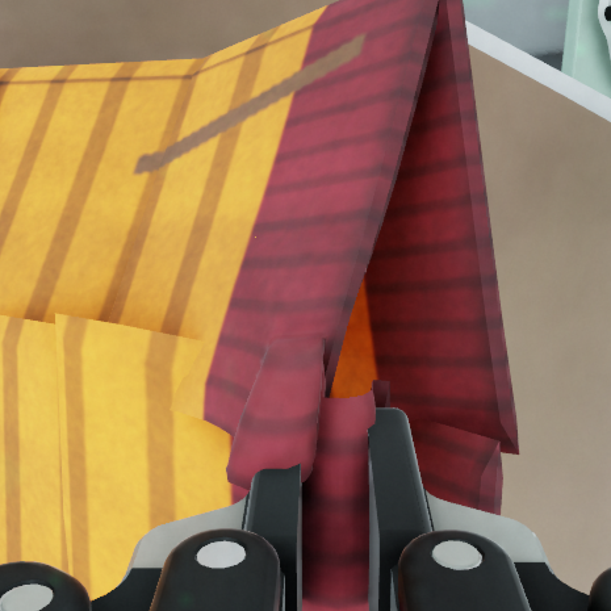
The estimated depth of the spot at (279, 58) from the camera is 17.7 centimetres.
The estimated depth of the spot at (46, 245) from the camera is 21.7 centimetres.
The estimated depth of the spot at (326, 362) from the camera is 13.1 centimetres.
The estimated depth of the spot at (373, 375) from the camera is 17.6 centimetres.
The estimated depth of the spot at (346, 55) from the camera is 15.9 centimetres.
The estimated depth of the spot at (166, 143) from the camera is 20.4 centimetres.
